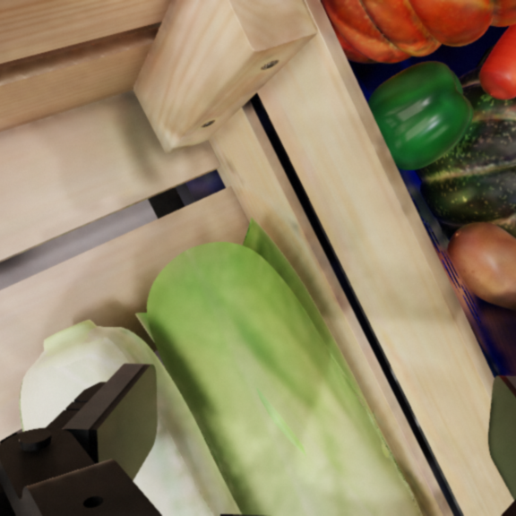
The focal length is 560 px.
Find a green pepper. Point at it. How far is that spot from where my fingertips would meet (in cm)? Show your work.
Where the fingertips would meet: pixel (323, 395), depth ≈ 15.0 cm
Green pepper: pixel (426, 109), depth ≈ 40.7 cm
Ahead = object depth - fingertip depth = 40.7 - 15.0 = 25.7 cm
Right of the fingertips ≈ 7.7 cm
Down from the fingertips ≈ -14.4 cm
Straight-line distance = sqrt(ahead^2 + right^2 + down^2) = sqrt(25.7^2 + 7.7^2 + (-14.4)^2) = 30.4 cm
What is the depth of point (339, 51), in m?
0.203
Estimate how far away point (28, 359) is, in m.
0.266
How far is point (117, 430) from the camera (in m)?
0.117
